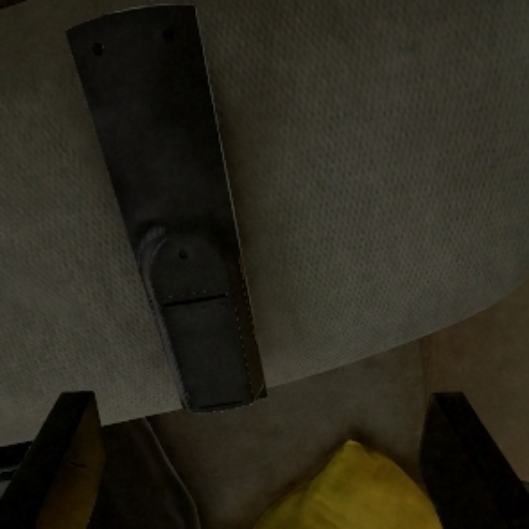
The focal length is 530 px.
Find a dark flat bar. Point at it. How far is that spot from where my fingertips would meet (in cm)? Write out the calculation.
Where the fingertips would meet: at (260, 402), depth ≈ 12.6 cm
Dark flat bar: at (151, 74), depth ≈ 20.1 cm
Forward = object depth - fingertip depth = 20.1 - 12.6 = 7.5 cm
Right of the fingertips ≈ -3.9 cm
Down from the fingertips ≈ -11.5 cm
Total distance = sqrt(forward^2 + right^2 + down^2) = sqrt(7.5^2 + (-3.9)^2 + (-11.5)^2) = 14.3 cm
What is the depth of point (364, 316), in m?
0.297
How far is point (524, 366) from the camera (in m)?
1.255
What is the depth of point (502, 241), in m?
0.271
